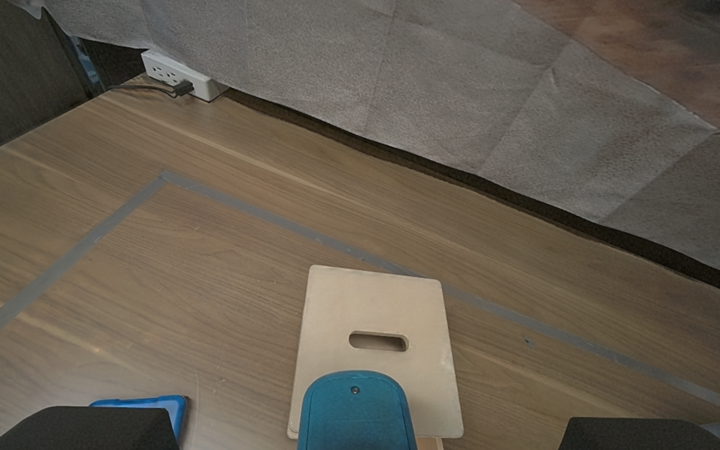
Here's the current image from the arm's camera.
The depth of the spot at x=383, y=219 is 537 mm.
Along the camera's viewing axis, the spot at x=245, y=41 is 511 mm out.
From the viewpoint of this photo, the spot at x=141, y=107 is 568 mm away.
